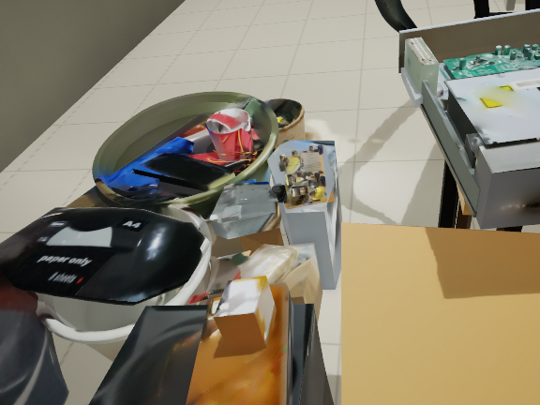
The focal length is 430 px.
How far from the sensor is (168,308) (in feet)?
1.622

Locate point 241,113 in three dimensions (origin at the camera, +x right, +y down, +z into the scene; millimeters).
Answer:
(-66, -206, 1015)

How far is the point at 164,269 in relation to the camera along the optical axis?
2.222 ft

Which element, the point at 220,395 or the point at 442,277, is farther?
the point at 442,277

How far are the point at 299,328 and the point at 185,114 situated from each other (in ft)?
2.993

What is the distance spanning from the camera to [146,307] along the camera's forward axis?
50.1 cm

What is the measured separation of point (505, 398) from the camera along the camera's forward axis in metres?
0.355

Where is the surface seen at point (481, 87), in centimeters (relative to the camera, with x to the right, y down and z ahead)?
(22.6, -12.3, 45.4)

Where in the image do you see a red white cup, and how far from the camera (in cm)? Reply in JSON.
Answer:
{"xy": [228, 137], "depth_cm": 95.4}

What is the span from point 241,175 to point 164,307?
18.43 inches

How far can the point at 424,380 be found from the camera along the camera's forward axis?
0.379 metres

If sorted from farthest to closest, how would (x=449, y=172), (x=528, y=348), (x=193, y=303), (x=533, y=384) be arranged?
(x=449, y=172)
(x=193, y=303)
(x=528, y=348)
(x=533, y=384)

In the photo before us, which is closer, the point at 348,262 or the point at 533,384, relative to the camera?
the point at 533,384

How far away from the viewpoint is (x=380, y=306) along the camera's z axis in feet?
1.454

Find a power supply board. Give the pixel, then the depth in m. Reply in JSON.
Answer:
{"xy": [310, 170], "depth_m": 0.888}

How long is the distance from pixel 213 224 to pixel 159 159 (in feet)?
1.043

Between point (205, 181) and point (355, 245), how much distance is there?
0.502 m

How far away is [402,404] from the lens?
1.207 ft

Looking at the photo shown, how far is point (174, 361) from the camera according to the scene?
0.443m
